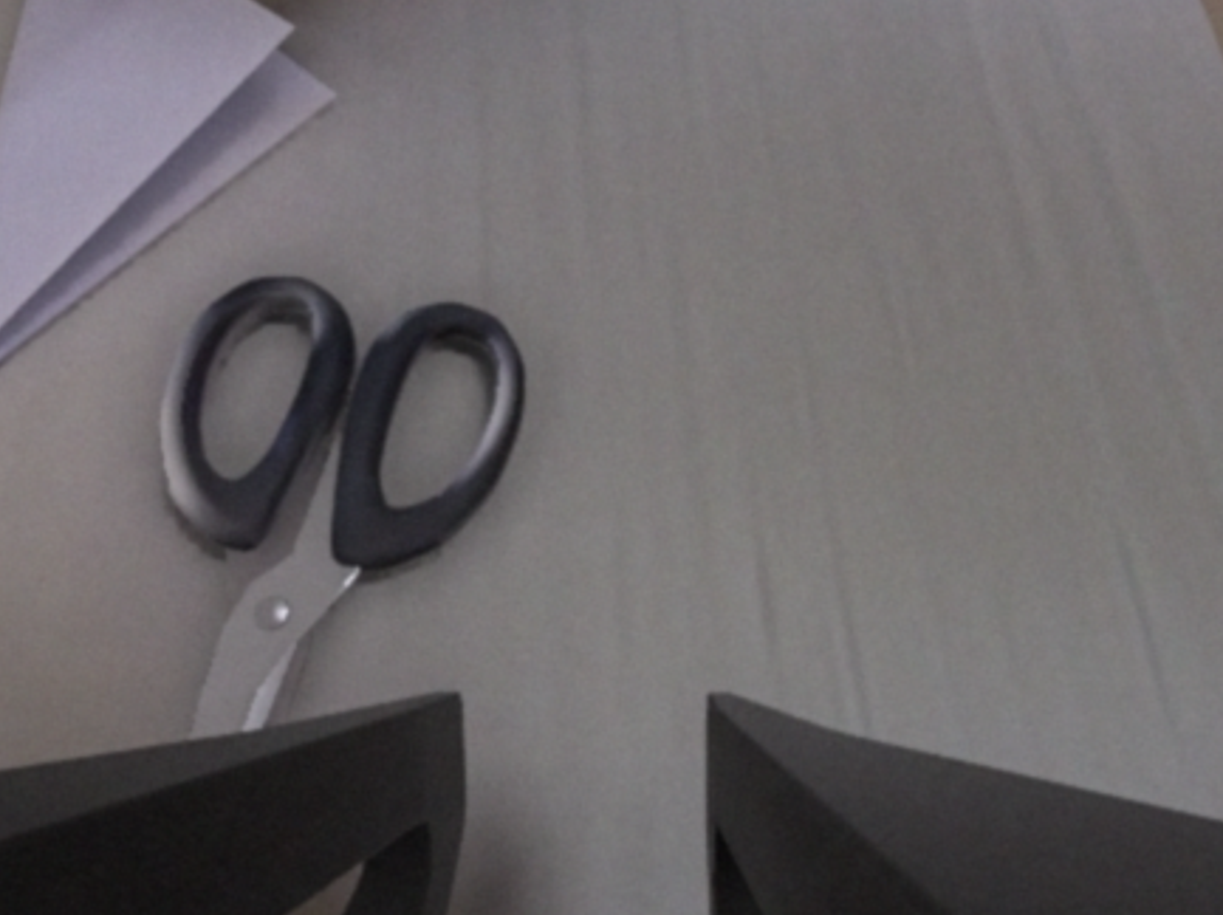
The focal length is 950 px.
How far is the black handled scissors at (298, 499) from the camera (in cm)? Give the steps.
Actual size ≈ 5.3 cm
Edge pixels: (183, 512), (502, 478)
Size in the image = √((502 − 183)² + (512 − 478)²) = 321 px
Depth = focal length × actual size ÷ size in the image = 950 × 5.3 ÷ 321 = 15.7 cm
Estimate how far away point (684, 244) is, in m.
0.192
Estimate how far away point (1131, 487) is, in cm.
17.1
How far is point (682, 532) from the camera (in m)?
0.168
